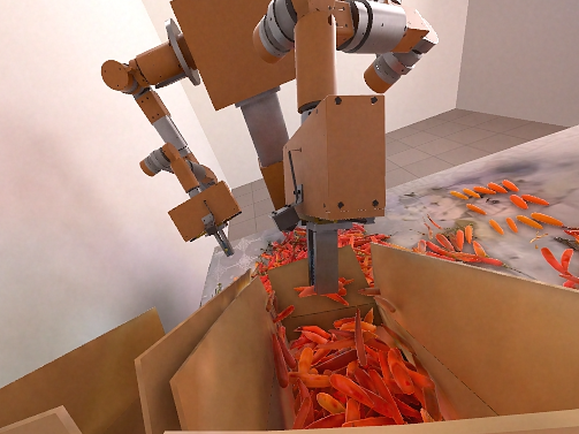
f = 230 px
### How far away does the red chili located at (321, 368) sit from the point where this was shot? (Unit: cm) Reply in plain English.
The distance between the camera and the red chili located at (321, 368) comes out to 26.5 cm.

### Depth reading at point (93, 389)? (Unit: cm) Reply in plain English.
The camera sees point (93, 389) at a depth of 20.1 cm.

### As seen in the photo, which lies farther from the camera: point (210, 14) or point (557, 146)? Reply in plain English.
From the camera's viewpoint, the farther of point (210, 14) and point (557, 146) is point (557, 146).

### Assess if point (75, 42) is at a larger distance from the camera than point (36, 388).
Yes.

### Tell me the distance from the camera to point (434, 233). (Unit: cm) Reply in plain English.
Point (434, 233) is at a depth of 59.0 cm.

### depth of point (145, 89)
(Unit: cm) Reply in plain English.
The camera sees point (145, 89) at a depth of 70.8 cm.

